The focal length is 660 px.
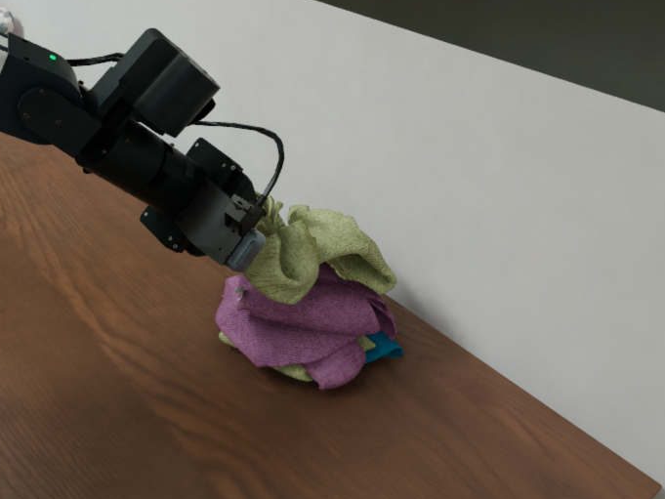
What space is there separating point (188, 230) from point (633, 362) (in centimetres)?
44.4

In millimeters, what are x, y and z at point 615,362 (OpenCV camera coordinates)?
(283, 113, 657)

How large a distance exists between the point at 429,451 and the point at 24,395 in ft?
1.356

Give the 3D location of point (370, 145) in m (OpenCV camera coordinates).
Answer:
(0.049, -0.134, 0.840)

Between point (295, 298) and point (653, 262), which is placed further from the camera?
point (295, 298)

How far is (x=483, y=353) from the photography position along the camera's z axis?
790 millimetres

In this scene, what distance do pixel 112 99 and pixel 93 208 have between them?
541 mm

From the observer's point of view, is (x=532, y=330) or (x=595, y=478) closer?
(x=595, y=478)

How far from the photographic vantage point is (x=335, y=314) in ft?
2.384

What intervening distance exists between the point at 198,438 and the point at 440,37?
0.490 meters

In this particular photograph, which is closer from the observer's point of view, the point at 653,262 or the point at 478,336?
the point at 653,262

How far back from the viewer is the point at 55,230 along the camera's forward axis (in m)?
0.954

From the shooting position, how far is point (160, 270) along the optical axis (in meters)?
0.894

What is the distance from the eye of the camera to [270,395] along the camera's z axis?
0.711 m

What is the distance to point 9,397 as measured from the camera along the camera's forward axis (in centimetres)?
67.3

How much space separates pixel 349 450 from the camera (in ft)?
2.148

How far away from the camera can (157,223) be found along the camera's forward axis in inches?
24.89
